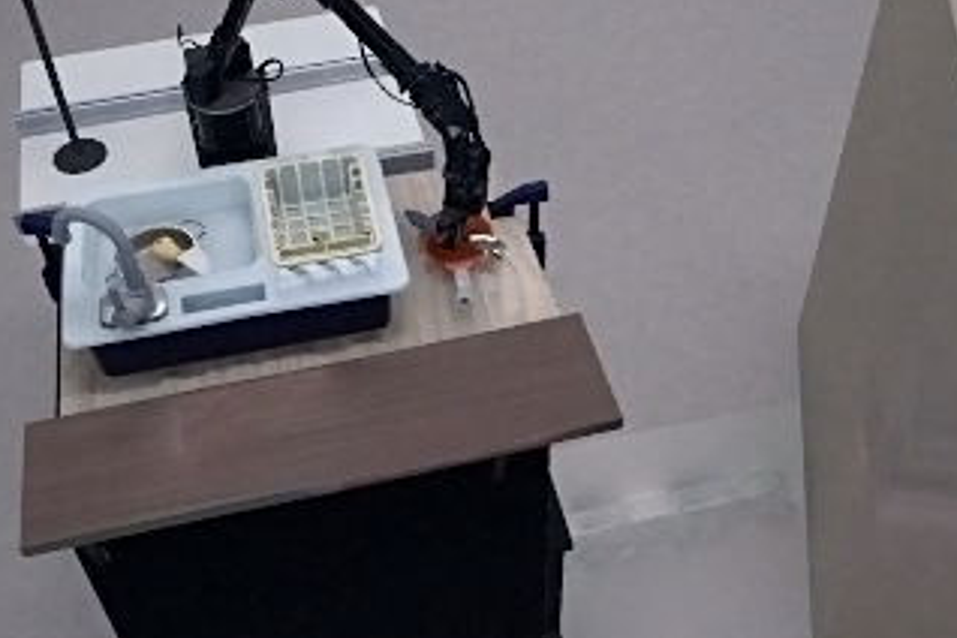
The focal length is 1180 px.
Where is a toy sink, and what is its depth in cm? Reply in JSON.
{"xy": [284, 311], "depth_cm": 133.4}
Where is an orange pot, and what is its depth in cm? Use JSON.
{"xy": [464, 257], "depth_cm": 148.5}
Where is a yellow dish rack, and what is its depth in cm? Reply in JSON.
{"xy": [290, 254], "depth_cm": 138.7}
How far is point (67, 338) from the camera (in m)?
1.299
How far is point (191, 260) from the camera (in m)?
1.411
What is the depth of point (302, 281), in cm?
133.2
